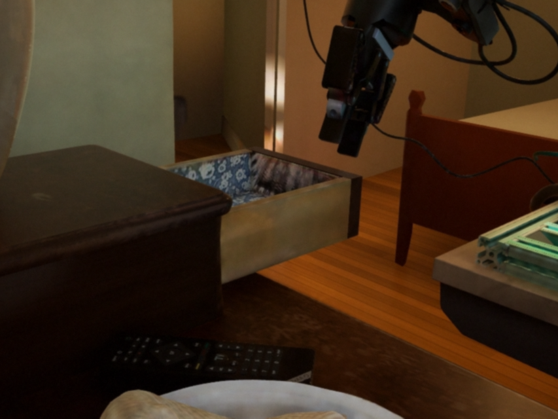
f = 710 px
the surface at (11,78) observed depth (cm)	49.9
the surface at (245,282) depth (cm)	73.4
nearest pick (the surface at (248,415), the surface at (303,179))	surface at (248,415)
Euclidean the surface at (245,282)–the surface at (267,171) (cm)	19.6
